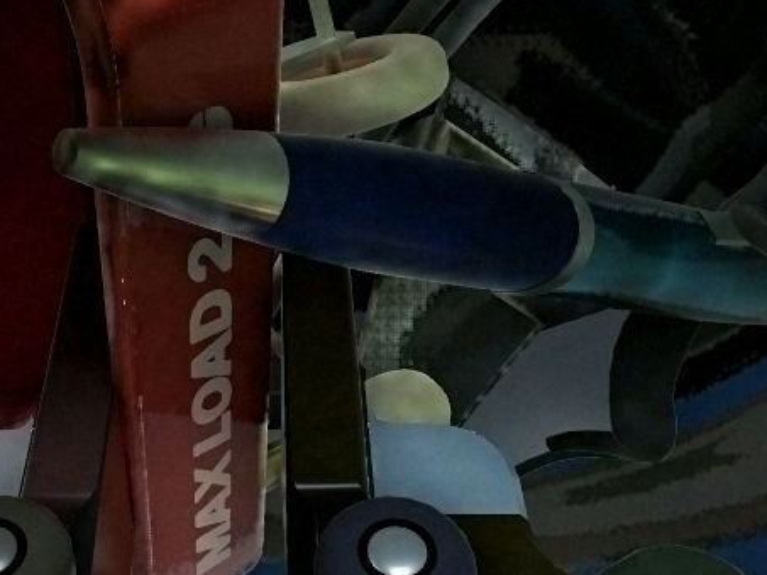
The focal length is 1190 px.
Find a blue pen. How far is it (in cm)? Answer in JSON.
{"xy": [640, 251], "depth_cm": 11.9}
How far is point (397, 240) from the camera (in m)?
0.10
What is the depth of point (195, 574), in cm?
13.1
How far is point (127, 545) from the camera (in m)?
0.11
